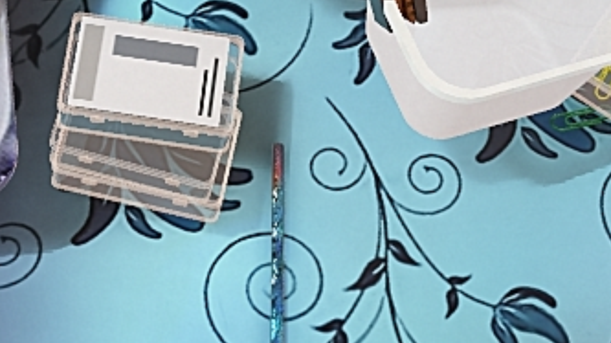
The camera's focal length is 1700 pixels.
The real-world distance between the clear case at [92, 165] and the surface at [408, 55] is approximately 5 inches.
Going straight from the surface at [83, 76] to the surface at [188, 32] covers 2 inches.
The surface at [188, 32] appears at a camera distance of 26 inches.
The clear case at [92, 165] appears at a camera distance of 26 inches.
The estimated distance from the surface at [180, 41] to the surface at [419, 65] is 4 inches.
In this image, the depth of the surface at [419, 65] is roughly 24 inches.
